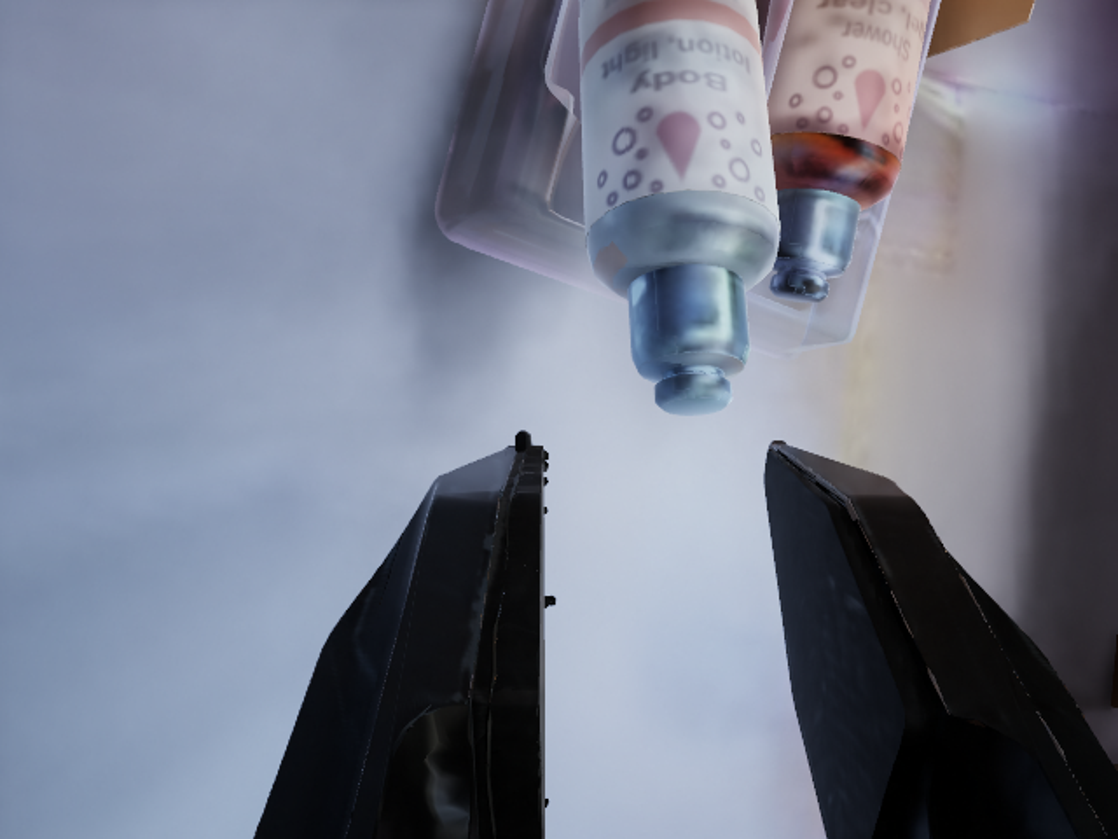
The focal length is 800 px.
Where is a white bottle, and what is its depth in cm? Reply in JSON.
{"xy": [704, 74], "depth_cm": 11.3}
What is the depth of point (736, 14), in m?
0.12
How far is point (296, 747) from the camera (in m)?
0.06
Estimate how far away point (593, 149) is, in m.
0.12
